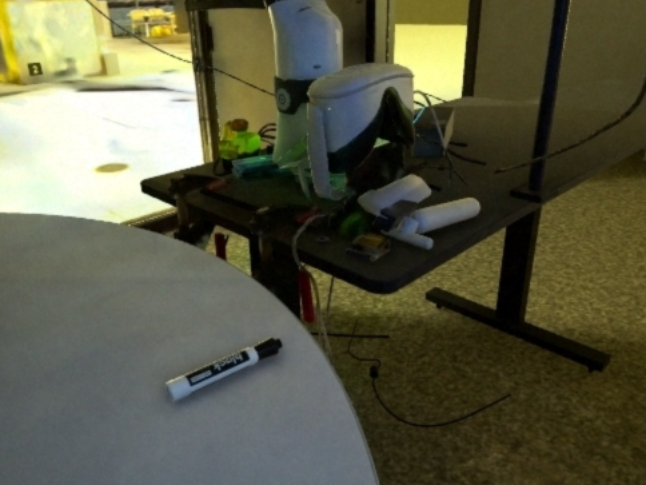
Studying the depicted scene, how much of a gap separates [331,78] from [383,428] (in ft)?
3.427

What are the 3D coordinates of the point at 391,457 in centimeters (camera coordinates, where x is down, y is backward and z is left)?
(53.6, -137.2, -17.1)

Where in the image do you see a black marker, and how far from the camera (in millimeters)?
(223,370), 516 millimeters

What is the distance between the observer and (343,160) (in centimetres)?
72.3

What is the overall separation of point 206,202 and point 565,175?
2.121ft

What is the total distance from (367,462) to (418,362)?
1.337 metres

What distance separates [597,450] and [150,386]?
127.1 cm

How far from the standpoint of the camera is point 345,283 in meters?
2.201

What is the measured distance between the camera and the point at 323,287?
7.135 feet

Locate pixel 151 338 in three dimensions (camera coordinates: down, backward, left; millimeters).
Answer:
(104, -590, 187)

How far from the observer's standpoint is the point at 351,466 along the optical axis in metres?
0.425

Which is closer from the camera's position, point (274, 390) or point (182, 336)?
point (274, 390)

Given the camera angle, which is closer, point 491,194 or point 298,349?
point 298,349

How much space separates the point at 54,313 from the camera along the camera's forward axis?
0.642m

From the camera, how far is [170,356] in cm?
56.1

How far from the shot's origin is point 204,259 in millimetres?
767

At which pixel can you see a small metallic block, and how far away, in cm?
(363,249), 72.7 cm

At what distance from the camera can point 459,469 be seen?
1336mm

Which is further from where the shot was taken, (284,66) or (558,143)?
(558,143)
